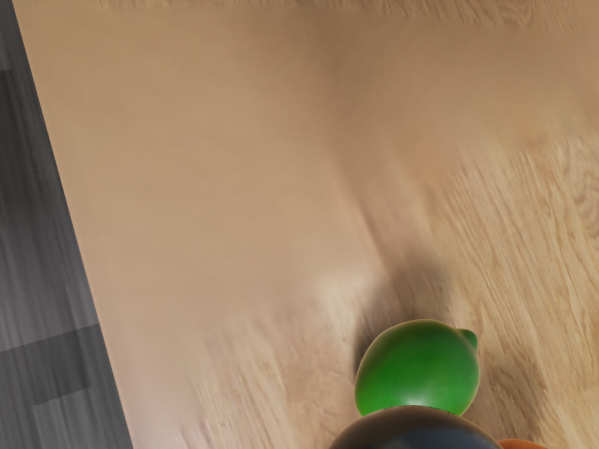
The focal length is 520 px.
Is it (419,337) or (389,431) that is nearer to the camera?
(389,431)

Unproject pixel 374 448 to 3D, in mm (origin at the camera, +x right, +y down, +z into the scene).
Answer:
(18, 53, 122)

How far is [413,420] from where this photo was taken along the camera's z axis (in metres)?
0.127

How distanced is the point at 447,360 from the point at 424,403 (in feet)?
0.092

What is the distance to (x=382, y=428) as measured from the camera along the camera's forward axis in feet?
0.417

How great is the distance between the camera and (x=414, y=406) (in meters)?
0.138

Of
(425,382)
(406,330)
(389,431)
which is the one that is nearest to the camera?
(389,431)

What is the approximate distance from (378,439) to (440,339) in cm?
20.0

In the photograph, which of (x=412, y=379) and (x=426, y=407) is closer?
(x=426, y=407)

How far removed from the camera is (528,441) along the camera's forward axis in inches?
13.26

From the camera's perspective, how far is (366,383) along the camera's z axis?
0.316 meters

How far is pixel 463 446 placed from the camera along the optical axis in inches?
4.73

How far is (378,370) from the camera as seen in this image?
0.311 m

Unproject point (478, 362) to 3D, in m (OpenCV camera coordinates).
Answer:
(0.110, 0.085, 0.319)

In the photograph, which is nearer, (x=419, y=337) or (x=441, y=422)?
(x=441, y=422)

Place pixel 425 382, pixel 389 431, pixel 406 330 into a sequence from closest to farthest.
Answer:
pixel 389 431, pixel 425 382, pixel 406 330

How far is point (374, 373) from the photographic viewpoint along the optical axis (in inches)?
12.33

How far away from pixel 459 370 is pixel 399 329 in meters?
0.043

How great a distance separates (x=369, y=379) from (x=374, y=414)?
185 mm

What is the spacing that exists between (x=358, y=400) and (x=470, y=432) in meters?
0.204

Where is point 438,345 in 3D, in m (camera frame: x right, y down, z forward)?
(0.083, 0.072, 0.309)

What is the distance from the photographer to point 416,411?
0.132 m
